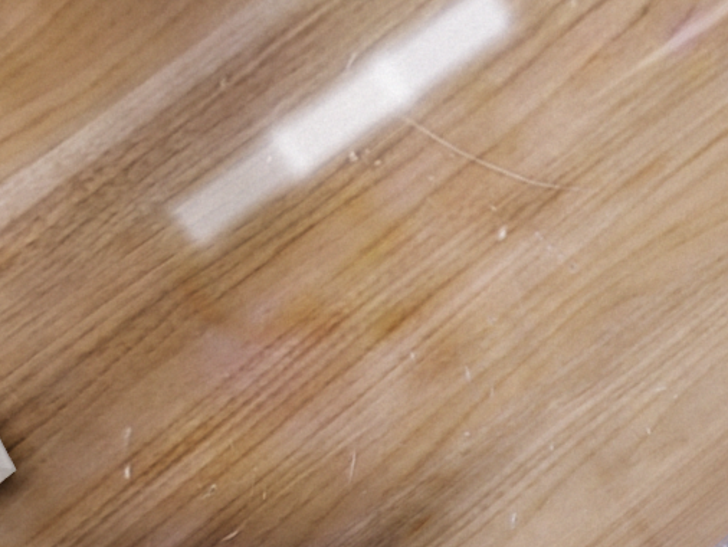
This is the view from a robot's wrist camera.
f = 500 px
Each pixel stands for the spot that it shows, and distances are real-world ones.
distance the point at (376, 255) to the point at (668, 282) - 14 cm.
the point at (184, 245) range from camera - 21 cm.
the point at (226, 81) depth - 21 cm.
